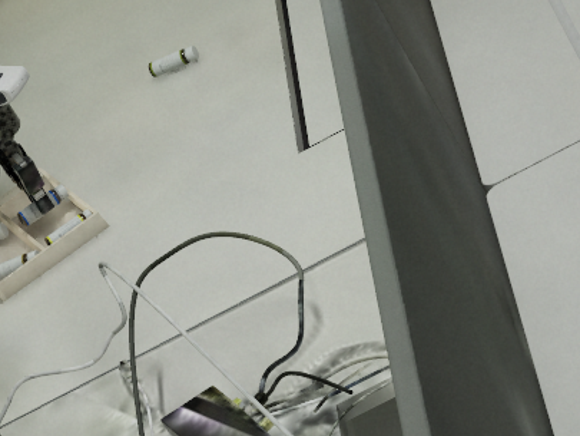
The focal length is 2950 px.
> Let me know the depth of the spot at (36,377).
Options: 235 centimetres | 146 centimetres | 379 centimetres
379 centimetres
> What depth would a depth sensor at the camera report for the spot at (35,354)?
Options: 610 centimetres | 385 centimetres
385 centimetres
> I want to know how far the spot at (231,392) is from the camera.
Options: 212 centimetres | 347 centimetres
347 centimetres
